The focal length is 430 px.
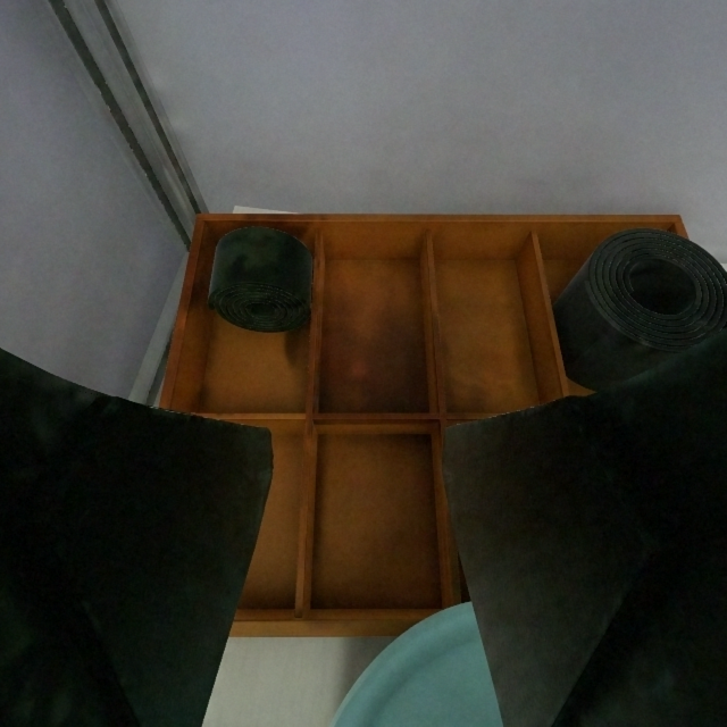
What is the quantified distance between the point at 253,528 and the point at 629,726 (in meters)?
0.068

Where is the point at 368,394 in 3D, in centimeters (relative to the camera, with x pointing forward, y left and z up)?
(29.4, -0.3, -2.1)

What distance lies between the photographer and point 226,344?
309mm

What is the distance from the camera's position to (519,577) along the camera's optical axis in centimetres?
5.5

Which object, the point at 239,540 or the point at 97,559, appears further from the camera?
the point at 239,540

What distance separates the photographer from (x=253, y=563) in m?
0.252

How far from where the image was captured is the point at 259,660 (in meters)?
0.240

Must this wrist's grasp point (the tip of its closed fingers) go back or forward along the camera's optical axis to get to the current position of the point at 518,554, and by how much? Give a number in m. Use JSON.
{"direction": "back", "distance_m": 0.043}

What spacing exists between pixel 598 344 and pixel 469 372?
0.081 meters

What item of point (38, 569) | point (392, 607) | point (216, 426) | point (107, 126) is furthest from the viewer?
point (107, 126)

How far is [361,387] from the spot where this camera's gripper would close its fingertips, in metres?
0.198

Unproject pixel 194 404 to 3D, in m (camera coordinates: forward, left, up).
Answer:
(0.281, 0.109, -0.027)

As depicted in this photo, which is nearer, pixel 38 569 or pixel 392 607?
pixel 38 569

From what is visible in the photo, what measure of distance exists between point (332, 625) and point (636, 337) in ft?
0.706

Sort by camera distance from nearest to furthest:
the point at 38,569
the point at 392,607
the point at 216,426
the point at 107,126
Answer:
the point at 38,569, the point at 216,426, the point at 392,607, the point at 107,126

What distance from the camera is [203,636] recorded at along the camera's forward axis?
0.063m

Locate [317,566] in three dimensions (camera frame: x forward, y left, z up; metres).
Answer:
(0.251, 0.027, -0.118)

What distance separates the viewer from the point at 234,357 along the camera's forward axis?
12.00 inches

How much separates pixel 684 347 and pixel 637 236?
0.075 metres

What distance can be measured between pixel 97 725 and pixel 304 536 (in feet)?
0.628

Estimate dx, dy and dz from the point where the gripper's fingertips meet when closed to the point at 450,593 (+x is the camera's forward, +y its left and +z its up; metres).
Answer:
(0.123, -0.046, -0.105)

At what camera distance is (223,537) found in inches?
2.76

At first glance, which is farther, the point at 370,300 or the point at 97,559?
the point at 370,300

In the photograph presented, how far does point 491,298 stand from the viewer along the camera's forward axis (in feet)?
1.068

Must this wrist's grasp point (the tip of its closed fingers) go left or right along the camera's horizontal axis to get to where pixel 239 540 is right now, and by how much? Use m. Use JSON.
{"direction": "left", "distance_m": 0.021}

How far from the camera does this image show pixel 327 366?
30.2cm

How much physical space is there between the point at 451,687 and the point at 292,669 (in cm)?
13.7
